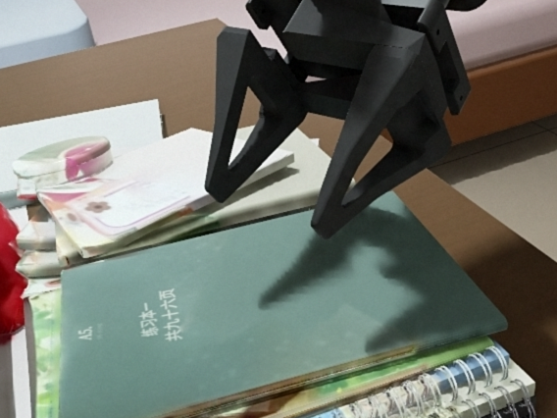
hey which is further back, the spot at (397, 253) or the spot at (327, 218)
The spot at (397, 253).
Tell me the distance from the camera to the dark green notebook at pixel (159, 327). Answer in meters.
~0.345 m.
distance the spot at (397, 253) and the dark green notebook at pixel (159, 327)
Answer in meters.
~0.134 m.
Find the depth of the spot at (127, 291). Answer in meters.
~0.375 m.
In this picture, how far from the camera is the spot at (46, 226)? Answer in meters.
~0.488 m.
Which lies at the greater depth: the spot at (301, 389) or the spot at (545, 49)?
The spot at (545, 49).
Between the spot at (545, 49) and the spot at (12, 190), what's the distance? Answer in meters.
~1.624 m.
